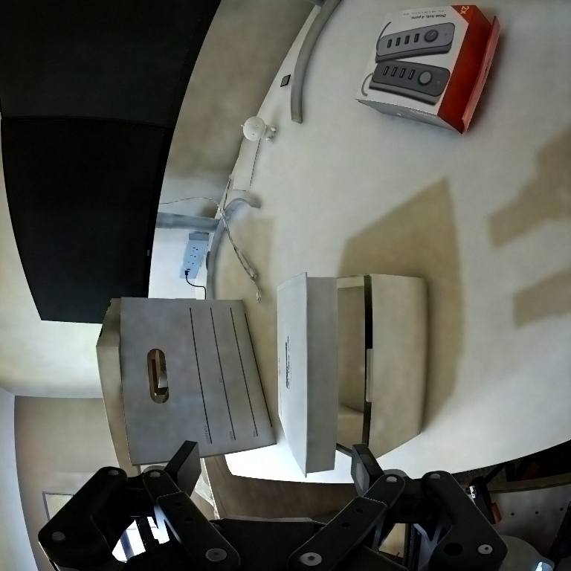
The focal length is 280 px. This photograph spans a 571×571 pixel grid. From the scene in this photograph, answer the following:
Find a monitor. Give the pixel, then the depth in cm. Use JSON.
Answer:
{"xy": [99, 230], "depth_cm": 52.0}

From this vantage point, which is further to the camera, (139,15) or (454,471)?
(139,15)

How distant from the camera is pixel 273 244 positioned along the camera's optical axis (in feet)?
1.59

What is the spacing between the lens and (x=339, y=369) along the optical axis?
32.6 centimetres

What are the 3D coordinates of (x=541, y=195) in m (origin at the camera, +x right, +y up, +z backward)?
(0.183, 0.065, -0.134)

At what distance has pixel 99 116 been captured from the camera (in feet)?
1.15

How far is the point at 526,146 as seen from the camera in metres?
0.14

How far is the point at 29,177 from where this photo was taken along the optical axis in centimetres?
36.1

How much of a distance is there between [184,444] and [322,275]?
277 millimetres

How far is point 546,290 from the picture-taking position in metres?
0.14

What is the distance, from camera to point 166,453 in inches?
14.62

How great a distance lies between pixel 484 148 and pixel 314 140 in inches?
10.36

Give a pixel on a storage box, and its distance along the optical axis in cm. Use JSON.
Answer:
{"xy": [204, 346], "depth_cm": 50.8}

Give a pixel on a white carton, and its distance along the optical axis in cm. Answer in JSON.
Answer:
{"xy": [355, 326], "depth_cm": 30.7}

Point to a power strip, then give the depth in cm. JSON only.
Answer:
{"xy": [197, 247], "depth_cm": 87.1}

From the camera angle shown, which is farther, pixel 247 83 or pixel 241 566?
pixel 247 83

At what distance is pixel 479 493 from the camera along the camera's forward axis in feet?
0.84

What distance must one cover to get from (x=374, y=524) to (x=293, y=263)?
0.38 m

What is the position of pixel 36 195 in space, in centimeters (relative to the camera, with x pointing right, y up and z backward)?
(-51.3, 18.4, -39.5)

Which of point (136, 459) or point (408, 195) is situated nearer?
point (408, 195)

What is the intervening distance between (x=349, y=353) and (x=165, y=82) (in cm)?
48.3
